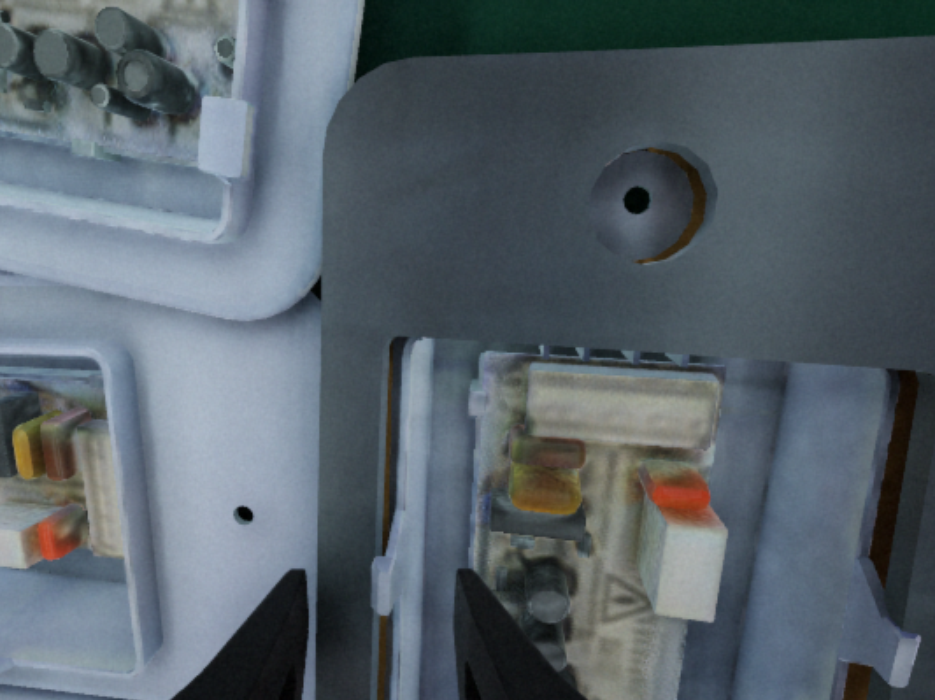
Of the surface at (179, 28) and the surface at (549, 485), the fingers are closer to the surface at (549, 485).
In this image, the depth of the surface at (481, 551) is roughly 12.3 cm.
The left/right gap between the gripper fingers and the surface at (481, 551) measures 2.2 cm to the right.
